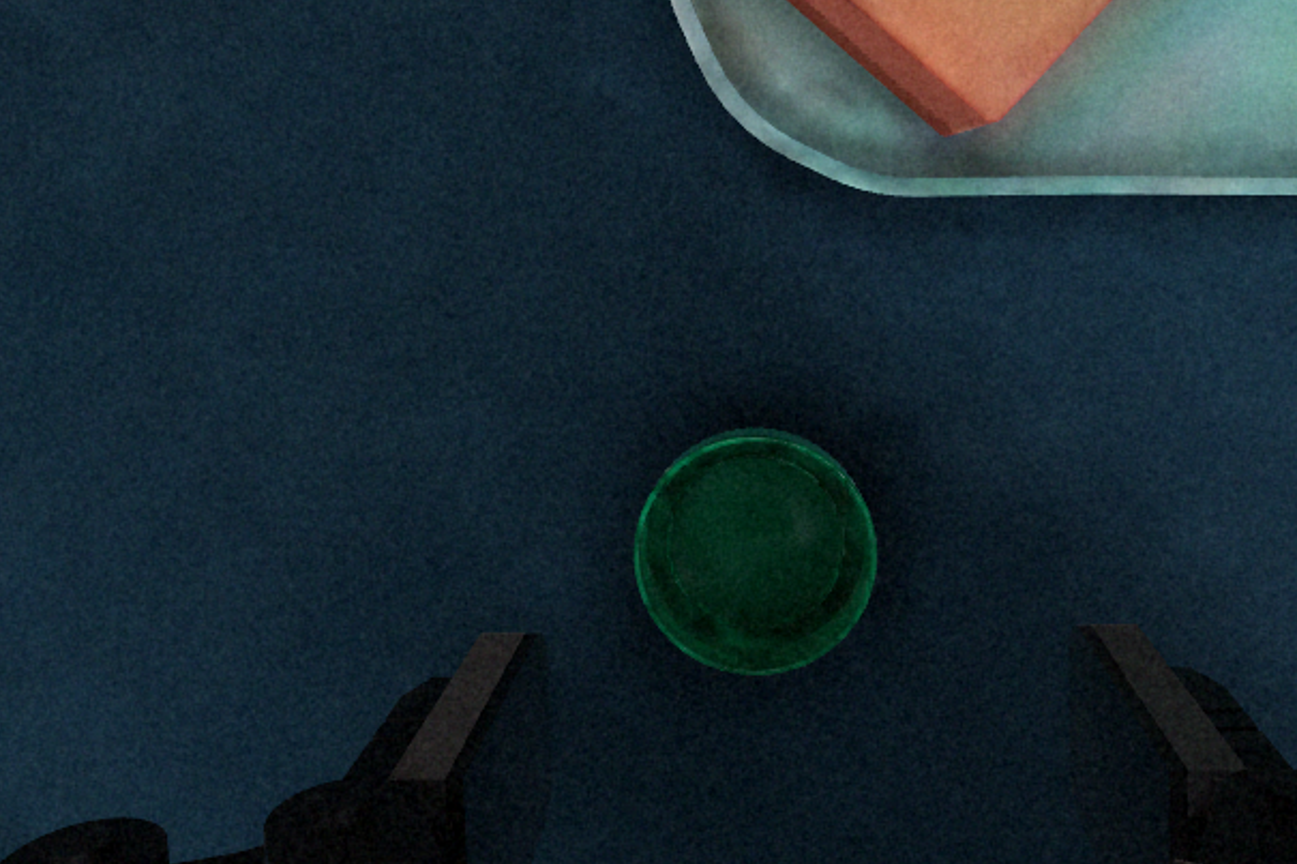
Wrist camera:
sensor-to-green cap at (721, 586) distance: 214 mm
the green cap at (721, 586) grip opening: 39 mm
